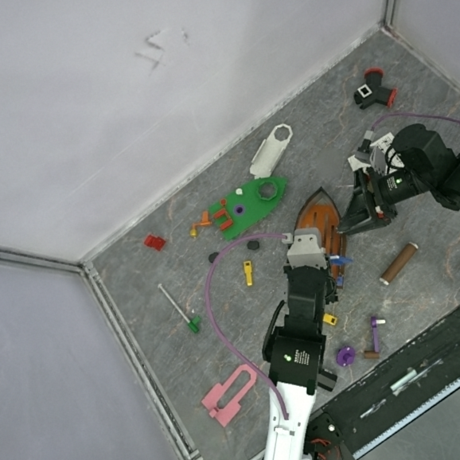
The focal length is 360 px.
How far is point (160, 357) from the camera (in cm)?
99.3
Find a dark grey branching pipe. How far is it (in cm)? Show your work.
Position in the image: (369, 92)
Edges: (363, 85), (393, 101)
Span in the image = sqrt((393 - 363)^2 + (101 - 85)^2) = 34 px
Actual span ≈ 8.8 cm
Distance from the camera = focal length * actual span / span in the image = 360 * 8.8 / 34 = 93.2 cm
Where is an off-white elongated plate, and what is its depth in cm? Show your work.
Position in the image: (263, 167)
Edges: (260, 145), (280, 157)
Span in the image = sqrt((280 - 260)^2 + (157 - 145)^2) = 23 px
Actual span ≈ 7.0 cm
Distance from the camera = focal length * actual span / span in the image = 360 * 7.0 / 23 = 109.6 cm
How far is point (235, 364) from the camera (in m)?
0.943
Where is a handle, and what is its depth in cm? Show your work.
Position in the image: (395, 267)
Edges: (382, 282), (414, 243)
Span in the image = sqrt((414 - 382)^2 + (282 - 243)^2) = 50 px
Actual span ≈ 12.3 cm
Distance from the camera = focal length * actual span / span in the image = 360 * 12.3 / 50 = 88.6 cm
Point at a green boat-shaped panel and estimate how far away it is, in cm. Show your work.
Position in the image: (243, 195)
Edges: (218, 226), (287, 179)
Span in the image = sqrt((287 - 218)^2 + (226 - 179)^2) = 83 px
Actual span ≈ 22.4 cm
Distance from the camera = focal length * actual span / span in the image = 360 * 22.4 / 83 = 97.2 cm
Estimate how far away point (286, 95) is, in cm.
108.5
